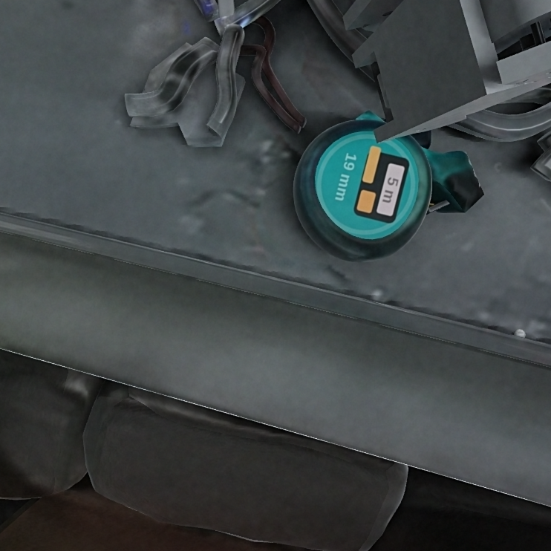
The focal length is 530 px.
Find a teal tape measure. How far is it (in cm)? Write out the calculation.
Pixel: (367, 179)
Edges: (301, 225), (430, 150)
Apparent size = sqrt((430 - 301)^2 + (225 - 150)^2) = 149 px
True size ≈ 6.7 cm
Distance from the camera = focal length * true size / apparent size = 530 * 6.7 / 149 = 23.8 cm
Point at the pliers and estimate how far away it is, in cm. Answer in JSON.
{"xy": [211, 96], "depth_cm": 28.1}
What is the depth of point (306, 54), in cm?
28.3
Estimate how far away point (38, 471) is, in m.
0.237
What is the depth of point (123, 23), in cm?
30.0
